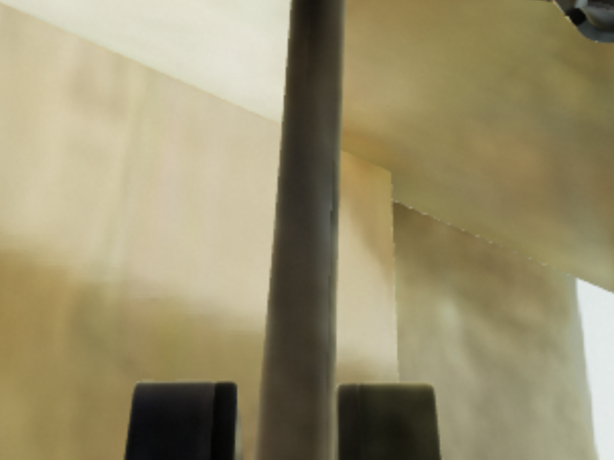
Query: Measure the surface at (104, 61) to the surface at (19, 369), straight line. Measure in inches. No need to be exact. Answer in a sentence.
Result: The estimated distance from the surface at (19, 369) to the surface at (104, 61) is 7 in.
Query: Estimate the camera's range to the surface at (104, 61). Measure in inches. No need to be exact. Answer in a sentence.
Result: Measured from the camera, the surface at (104, 61) is 27 in away.
Query: distance camera the surface at (386, 329)
Measure in inches. No need to be exact. Answer in a sentence.
Result: The estimated depth of the surface at (386, 329) from the camera is 28 in.
Query: I want to know how far the surface at (19, 369) is from the camera. Measure in inches. No need to be exact. Answer in a sentence.
Result: The surface at (19, 369) is at a depth of 23 in.
